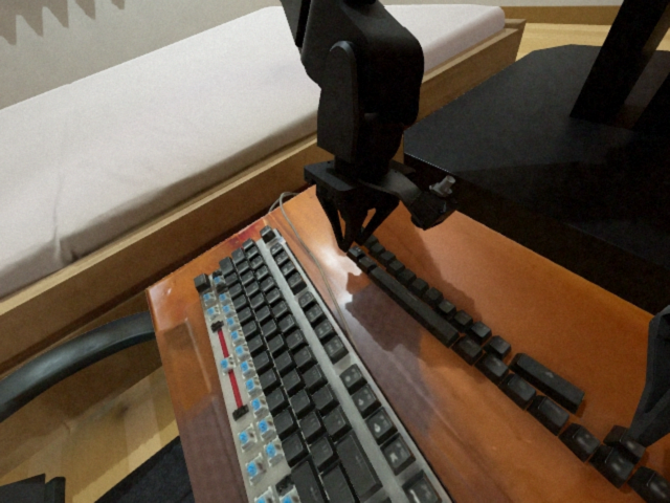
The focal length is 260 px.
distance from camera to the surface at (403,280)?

~30.8cm

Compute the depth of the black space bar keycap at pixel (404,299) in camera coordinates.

~29.0cm

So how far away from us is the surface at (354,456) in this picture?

~18.4cm

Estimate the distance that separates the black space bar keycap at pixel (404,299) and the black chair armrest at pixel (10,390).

~49.9cm

